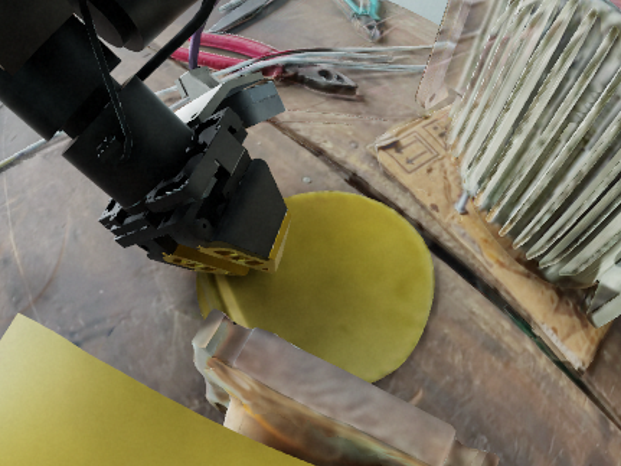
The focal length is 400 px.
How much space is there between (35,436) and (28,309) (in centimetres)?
17.6

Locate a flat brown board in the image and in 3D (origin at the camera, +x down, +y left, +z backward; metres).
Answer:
(444, 189), at (-0.039, -0.118, -0.342)

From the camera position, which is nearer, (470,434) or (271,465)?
(271,465)

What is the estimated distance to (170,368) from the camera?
0.779 feet

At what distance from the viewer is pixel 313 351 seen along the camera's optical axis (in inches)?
9.89

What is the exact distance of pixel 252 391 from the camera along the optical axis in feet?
0.446

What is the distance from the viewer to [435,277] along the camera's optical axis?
29.7 centimetres

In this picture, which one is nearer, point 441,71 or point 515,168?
point 515,168

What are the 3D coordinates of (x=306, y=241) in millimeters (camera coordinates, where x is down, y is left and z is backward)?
(6, 3, -299)

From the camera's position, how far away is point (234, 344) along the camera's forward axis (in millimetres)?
139

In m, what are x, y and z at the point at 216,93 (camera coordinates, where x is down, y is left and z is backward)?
(-0.081, 0.052, -0.217)

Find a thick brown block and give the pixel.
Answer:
(257,364)

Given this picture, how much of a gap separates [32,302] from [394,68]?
43.0 centimetres

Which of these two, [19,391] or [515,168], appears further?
[515,168]

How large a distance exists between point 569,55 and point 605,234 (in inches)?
4.72

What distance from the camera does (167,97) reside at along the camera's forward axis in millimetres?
379

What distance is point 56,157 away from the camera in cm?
32.5

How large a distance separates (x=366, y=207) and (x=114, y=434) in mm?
248

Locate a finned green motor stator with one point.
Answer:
[555,93]

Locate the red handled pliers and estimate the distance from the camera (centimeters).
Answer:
(294, 71), 39.7 centimeters

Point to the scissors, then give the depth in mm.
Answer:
(242, 10), 485 mm

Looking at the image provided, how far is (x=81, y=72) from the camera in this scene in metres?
0.151
